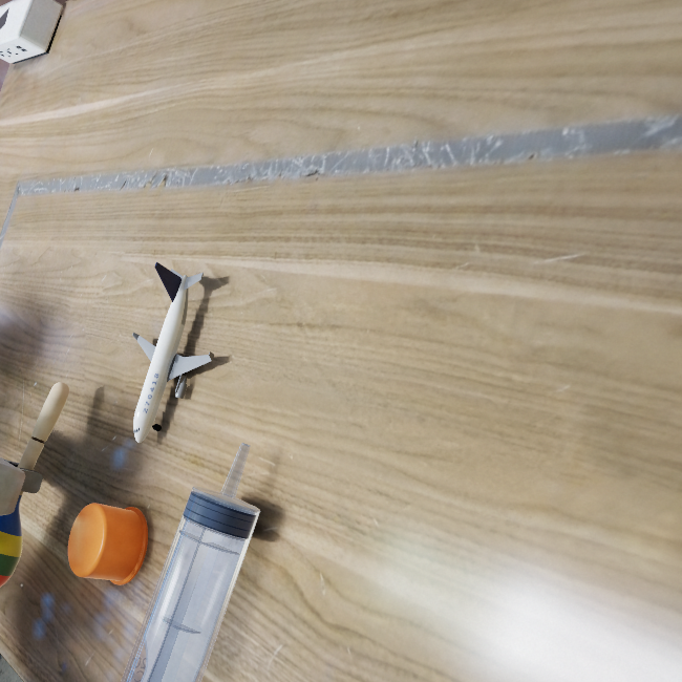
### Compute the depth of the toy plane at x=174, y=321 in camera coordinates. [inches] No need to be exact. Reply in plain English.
Estimated at 27 in.

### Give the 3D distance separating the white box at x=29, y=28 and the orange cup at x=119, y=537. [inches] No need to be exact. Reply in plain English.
It comes to 31 in.

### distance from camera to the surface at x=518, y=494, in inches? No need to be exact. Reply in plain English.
Maybe 18 in.

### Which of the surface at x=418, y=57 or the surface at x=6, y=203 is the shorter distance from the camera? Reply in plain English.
That would be the surface at x=418, y=57.

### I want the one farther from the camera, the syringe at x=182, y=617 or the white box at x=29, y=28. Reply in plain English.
The more distant is the white box.

